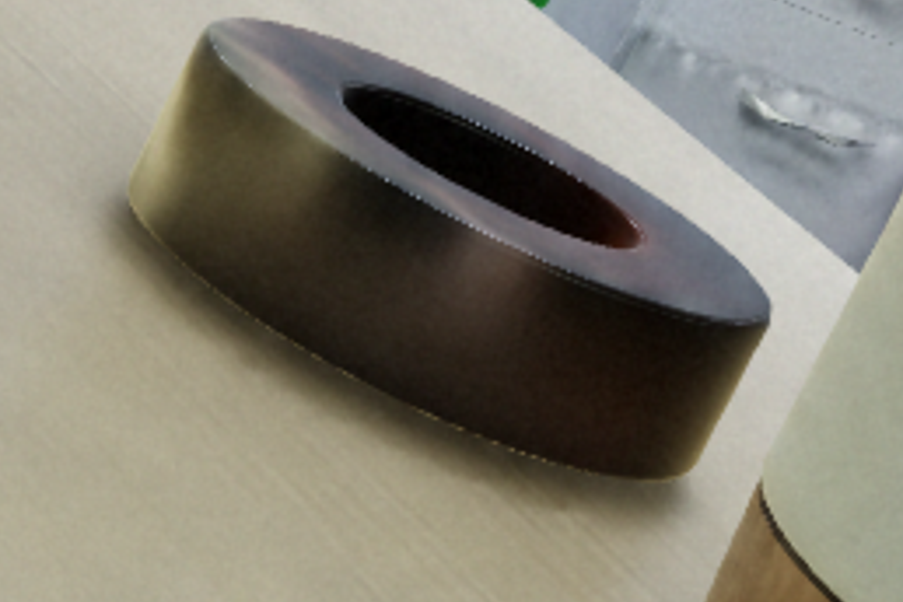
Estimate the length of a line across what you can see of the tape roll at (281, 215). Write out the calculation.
True span ≈ 6.4 cm
Edges: (161, 109), (732, 395)
Apparent span = √((732 - 161)² + (395 - 109)²) = 639 px
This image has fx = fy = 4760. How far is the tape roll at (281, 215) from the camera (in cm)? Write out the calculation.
Depth = focal length · true span / apparent span = 4760 · 6.4 / 639 = 47.7 cm
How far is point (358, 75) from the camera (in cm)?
50.1
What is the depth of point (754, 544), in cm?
35.7
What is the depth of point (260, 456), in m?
0.424
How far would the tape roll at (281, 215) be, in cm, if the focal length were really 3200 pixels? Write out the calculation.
Depth = focal length · true span / apparent span = 3200 · 6.4 / 639 = 32.1 cm
